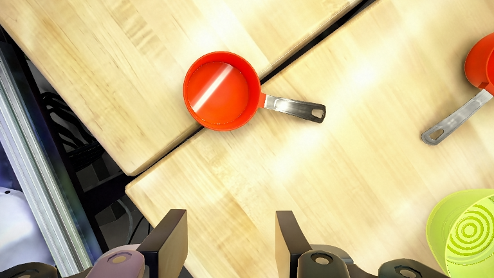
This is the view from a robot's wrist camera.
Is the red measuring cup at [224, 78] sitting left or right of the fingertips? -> Hmm, left.
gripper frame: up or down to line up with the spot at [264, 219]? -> For pointing at the spot at [264, 219], the required vertical shift in the gripper's frame is down.
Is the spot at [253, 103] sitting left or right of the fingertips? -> Hmm, right.
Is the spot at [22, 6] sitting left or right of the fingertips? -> Hmm, left.
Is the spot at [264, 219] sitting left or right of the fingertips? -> Hmm, right.
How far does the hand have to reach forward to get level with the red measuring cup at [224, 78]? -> That'd be 15.4 cm.
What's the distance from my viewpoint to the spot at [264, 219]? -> 28.2 cm.
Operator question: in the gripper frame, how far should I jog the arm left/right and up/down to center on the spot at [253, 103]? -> It's 1.3 cm to the right and 6.8 cm up.
